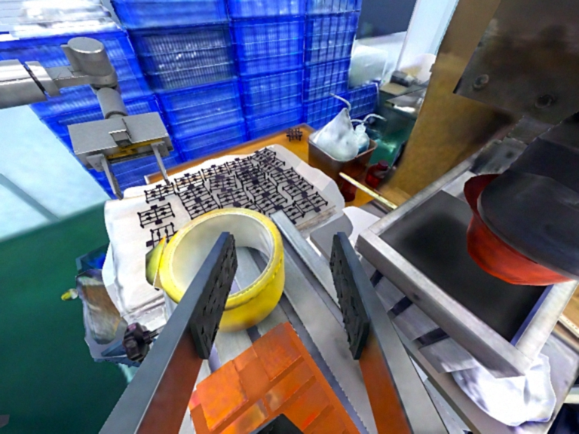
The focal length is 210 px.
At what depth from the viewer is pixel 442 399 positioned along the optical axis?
237mm

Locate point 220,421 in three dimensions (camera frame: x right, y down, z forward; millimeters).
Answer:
(-36, 107, 109)

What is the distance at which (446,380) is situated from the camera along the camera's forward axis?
0.665 ft

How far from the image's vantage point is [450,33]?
240 millimetres

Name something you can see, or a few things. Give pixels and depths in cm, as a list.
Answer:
- white sheet (122, 236): 40.5 cm

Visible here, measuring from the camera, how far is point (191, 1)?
3.129 ft

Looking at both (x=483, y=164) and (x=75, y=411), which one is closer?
(x=483, y=164)

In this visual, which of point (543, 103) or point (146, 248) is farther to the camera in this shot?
point (146, 248)

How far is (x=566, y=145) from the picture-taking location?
3.71 inches

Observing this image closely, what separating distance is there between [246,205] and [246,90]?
1187 millimetres

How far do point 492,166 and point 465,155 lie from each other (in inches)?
3.17

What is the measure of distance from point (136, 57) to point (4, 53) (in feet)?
1.348

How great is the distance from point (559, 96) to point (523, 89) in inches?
0.82

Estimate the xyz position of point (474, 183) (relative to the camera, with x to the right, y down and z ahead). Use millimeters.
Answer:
(109, -20, 123)

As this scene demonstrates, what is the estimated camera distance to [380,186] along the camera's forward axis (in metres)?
0.415

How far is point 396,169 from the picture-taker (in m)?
0.379

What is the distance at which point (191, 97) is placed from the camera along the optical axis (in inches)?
47.01

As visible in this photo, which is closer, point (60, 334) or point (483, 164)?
point (483, 164)
